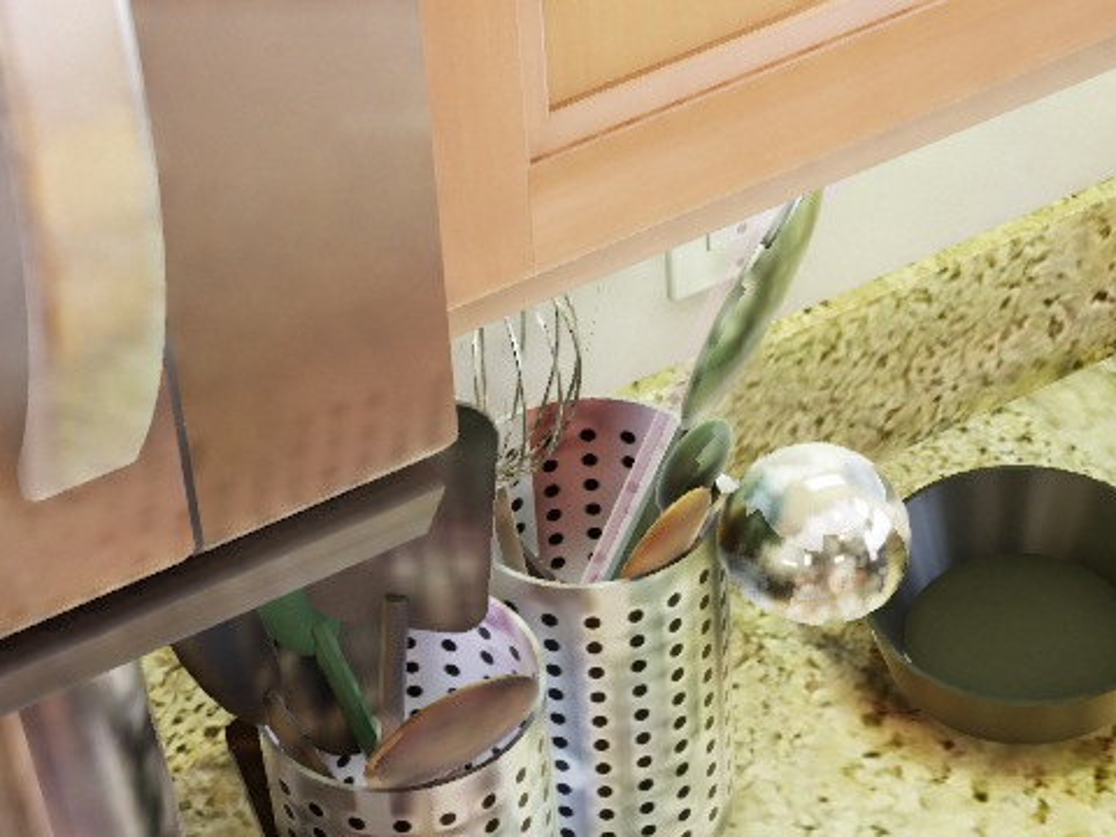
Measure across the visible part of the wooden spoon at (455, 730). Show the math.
Physical size ≈ 7.3 cm
Edge pixels: (372, 787), (534, 678)
Apparent size = √((534 − 372)² + (787 − 678)²) = 195 px
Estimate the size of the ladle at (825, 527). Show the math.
Physical size ≈ 7.0 cm
Edge pixels: (730, 576), (897, 492)
Apparent size = √((897 − 730)² + (576 − 492)²) = 187 px
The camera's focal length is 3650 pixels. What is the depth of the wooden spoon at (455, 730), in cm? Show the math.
Distance = focal length × physical size / apparent size = 3650 × 7.3 / 195 = 136.6 cm
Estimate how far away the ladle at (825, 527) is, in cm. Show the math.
Distance = focal length × physical size / apparent size = 3650 × 7.0 / 187 = 136.6 cm
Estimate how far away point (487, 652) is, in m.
1.423
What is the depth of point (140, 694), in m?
1.338
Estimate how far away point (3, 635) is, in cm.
90.7
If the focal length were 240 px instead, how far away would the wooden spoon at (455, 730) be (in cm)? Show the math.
Distance = focal length × physical size / apparent size = 240 × 7.3 / 195 = 9.0 cm
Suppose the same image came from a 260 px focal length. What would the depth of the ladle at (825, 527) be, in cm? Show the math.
Distance = focal length × physical size / apparent size = 260 × 7.0 / 187 = 9.7 cm
